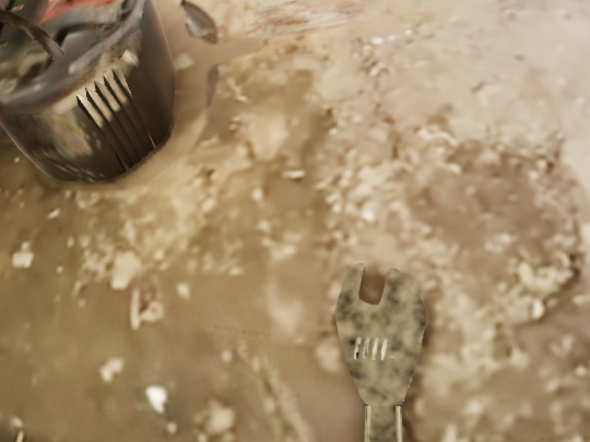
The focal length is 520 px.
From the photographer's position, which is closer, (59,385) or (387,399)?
(387,399)

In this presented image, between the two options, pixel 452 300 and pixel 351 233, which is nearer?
pixel 452 300

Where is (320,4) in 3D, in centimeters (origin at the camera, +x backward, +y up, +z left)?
(-29.6, 13.1, -1.3)

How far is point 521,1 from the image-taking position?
0.887 ft

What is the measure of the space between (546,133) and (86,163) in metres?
0.230

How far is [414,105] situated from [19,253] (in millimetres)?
229

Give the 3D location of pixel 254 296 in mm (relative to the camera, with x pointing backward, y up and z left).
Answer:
(-227, -33, 18)

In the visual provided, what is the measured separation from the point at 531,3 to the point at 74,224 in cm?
29.2

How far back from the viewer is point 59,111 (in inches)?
8.35

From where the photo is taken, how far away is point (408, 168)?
23.8 centimetres

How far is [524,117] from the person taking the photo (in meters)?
0.237

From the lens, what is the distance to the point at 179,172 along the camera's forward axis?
262 mm

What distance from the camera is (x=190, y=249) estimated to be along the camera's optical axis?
242 mm

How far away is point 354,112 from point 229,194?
75mm

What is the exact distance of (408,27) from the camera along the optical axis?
10.86 inches

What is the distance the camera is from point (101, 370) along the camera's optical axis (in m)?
0.225
